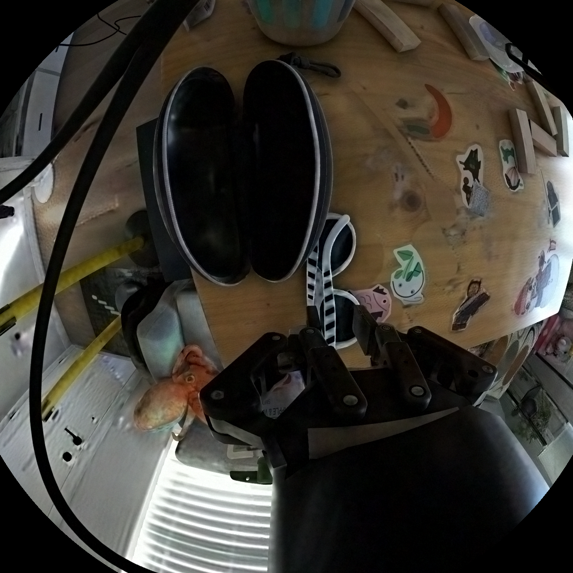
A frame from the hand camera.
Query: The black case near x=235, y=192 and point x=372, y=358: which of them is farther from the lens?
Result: black case near x=235, y=192
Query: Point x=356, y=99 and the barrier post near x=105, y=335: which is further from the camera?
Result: barrier post near x=105, y=335
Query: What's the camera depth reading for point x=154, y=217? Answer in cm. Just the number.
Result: 69.2
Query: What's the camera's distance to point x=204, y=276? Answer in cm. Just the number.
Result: 13.8
